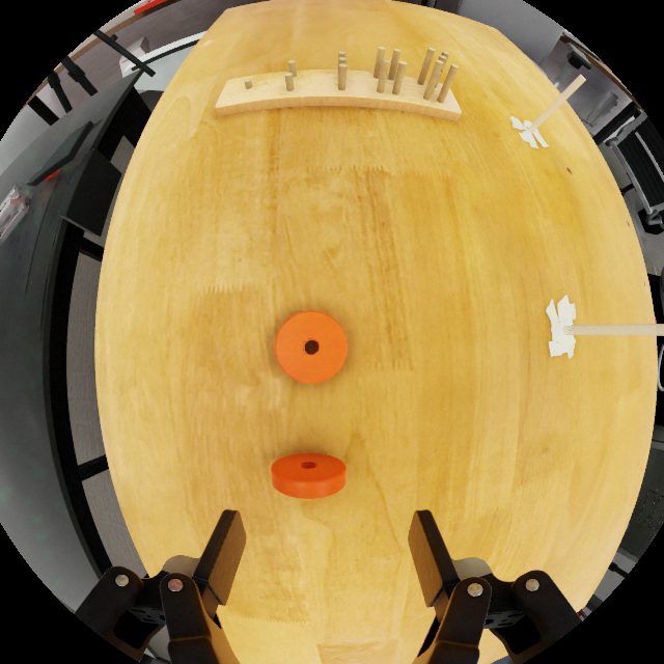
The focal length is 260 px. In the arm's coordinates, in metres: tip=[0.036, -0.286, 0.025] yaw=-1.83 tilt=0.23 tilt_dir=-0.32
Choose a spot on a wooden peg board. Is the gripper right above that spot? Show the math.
Wooden peg board: at (350, 91)
Spot straight below the gripper: (327, 476)
Error right in the picture ~ 0.018 m
Error up in the picture ~ 0.278 m
Picture right, in the arm's axes = (cos(yaw), sin(yaw)) = (cos(-1.83), sin(-1.83)) = (-0.256, -0.967)
Picture up, in the arm's axes = (-sin(yaw), cos(yaw)) = (0.967, -0.256)
Move = error right * picture right + error up * picture up = 0.018 * (-0.256, -0.967) + 0.278 * (0.967, -0.256) = (0.264, -0.089) m
New position = tip + move = (0.036, -0.286) + (0.264, -0.089) = (0.300, -0.375) m
Length of the move = sqrt(0.264**2 + (-0.089)**2) = 0.279 m
Lined up (within 0.02 m)? 0.279 >= 0.02, so no
